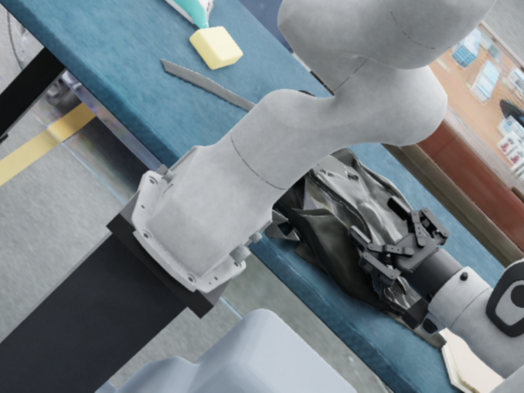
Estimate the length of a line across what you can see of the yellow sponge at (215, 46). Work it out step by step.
True size ≈ 7.9 cm
Edges: (202, 28), (229, 64)
Size in pixels = sqrt((229 - 202)^2 + (64 - 28)^2) = 45 px
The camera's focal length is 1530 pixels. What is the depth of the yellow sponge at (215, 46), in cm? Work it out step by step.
Depth = focal length * true size / size in pixels = 1530 * 7.9 / 45 = 268.6 cm
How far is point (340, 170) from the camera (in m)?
2.612
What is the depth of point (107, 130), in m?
3.964
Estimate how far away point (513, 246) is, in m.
3.438
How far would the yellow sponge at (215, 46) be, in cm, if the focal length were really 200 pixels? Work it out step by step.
Depth = focal length * true size / size in pixels = 200 * 7.9 / 45 = 35.1 cm
